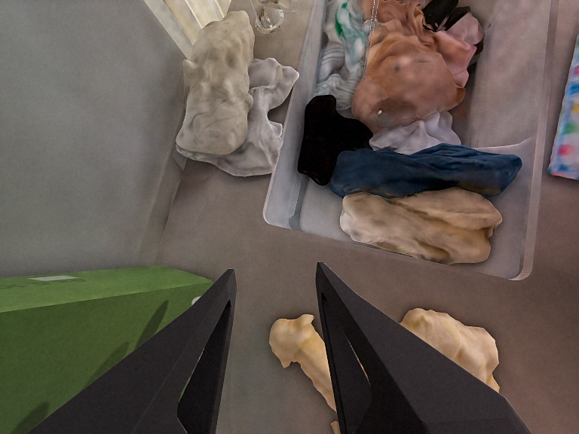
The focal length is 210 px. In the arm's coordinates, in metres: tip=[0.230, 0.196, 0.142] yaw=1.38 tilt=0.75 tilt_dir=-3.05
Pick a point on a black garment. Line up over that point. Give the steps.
Black garment: at (322, 146)
Spot straight below the gripper: (311, 262)
Error right in the image ≈ 0.021 m
Error up in the image ≈ 0.210 m
Image right, in the arm's axes = (cos(yaw), sin(yaw)) = (cos(1.38), sin(1.38)) = (0.190, 0.982)
Image up, in the arm's axes = (-sin(yaw), cos(yaw)) = (-0.982, 0.190)
Move = error right × image right + error up × image up = 0.021 × (0.190, 0.982) + 0.210 × (-0.982, 0.190) = (-0.202, 0.061) m
New position = tip + move = (0.230, 0.196) + (-0.202, 0.061) = (0.028, 0.257) m
Length of the move = √((-0.202)² + 0.061²) = 0.211 m
Already lined up (within 0.02 m)? 0.211 ≥ 0.02, so no
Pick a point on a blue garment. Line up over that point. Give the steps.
Blue garment: at (445, 158)
Spot straight below the gripper: (311, 262)
Error right in the image ≈ 0.174 m
Error up in the image ≈ 0.125 m
Image right, in the arm's axes = (cos(yaw), sin(yaw)) = (cos(1.38), sin(1.38)) = (0.190, 0.982)
Image up, in the arm's axes = (-sin(yaw), cos(yaw)) = (-0.982, 0.190)
Move = error right × image right + error up × image up = 0.174 × (0.190, 0.982) + 0.125 × (-0.982, 0.190) = (-0.090, 0.195) m
New position = tip + move = (0.230, 0.196) + (-0.090, 0.195) = (0.140, 0.391) m
Length of the move = √((-0.090)² + 0.195²) = 0.215 m
Already lined up (within 0.02 m)? 0.215 ≥ 0.02, so no
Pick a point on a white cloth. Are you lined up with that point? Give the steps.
White cloth: at (262, 154)
Spot straight below the gripper: (311, 262)
Error right in the image ≈ -0.056 m
Error up in the image ≈ 0.147 m
Image right, in the arm's axes = (cos(yaw), sin(yaw)) = (cos(1.38), sin(1.38)) = (0.190, 0.982)
Image up, in the arm's axes = (-sin(yaw), cos(yaw)) = (-0.982, 0.190)
Move = error right × image right + error up × image up = -0.056 × (0.190, 0.982) + 0.147 × (-0.982, 0.190) = (-0.155, -0.027) m
New position = tip + move = (0.230, 0.196) + (-0.155, -0.027) = (0.075, 0.169) m
Length of the move = √((-0.155)² + (-0.027)²) = 0.157 m
Lined up (within 0.02 m)? 0.157 ≥ 0.02, so no
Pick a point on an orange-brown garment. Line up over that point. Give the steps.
Orange-brown garment: at (409, 57)
Spot straight below the gripper: (311, 262)
Error right in the image ≈ 0.177 m
Error up in the image ≈ 0.338 m
Image right, in the arm's axes = (cos(yaw), sin(yaw)) = (cos(1.38), sin(1.38)) = (0.190, 0.982)
Image up, in the arm's axes = (-sin(yaw), cos(yaw)) = (-0.982, 0.190)
Move = error right × image right + error up × image up = 0.177 × (0.190, 0.982) + 0.338 × (-0.982, 0.190) = (-0.298, 0.238) m
New position = tip + move = (0.230, 0.196) + (-0.298, 0.238) = (-0.068, 0.434) m
Length of the move = √((-0.298)² + 0.238²) = 0.381 m
Already lined up (within 0.02 m)? 0.381 ≥ 0.02, so no
